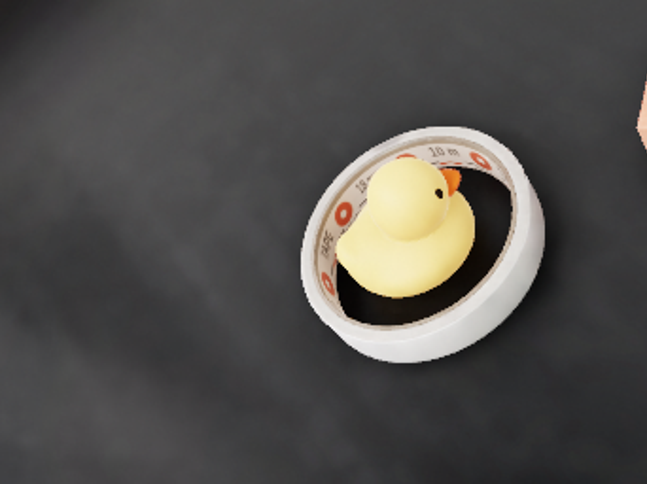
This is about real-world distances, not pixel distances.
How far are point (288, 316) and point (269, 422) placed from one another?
0.04 meters

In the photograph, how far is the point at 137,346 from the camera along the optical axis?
0.41m

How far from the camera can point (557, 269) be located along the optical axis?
334 millimetres

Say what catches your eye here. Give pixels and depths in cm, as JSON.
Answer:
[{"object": "yellow toy duck", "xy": [402, 242], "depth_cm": 34.3}, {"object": "white tape roll", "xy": [424, 341], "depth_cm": 32.7}]

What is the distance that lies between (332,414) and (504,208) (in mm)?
98

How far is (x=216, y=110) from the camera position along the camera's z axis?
46.7cm

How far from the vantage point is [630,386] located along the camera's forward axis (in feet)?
0.98

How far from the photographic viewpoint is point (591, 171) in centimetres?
34.8

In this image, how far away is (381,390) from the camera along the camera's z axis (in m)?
0.34

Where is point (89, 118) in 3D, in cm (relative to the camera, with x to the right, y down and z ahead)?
(-12.1, -6.3, 51.5)

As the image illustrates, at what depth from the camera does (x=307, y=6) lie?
47.2 cm

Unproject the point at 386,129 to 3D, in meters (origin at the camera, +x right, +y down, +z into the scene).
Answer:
(0.026, -0.045, 0.407)

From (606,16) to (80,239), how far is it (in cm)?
25.5

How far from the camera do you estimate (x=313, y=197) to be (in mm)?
408

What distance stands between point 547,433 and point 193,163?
0.22 m
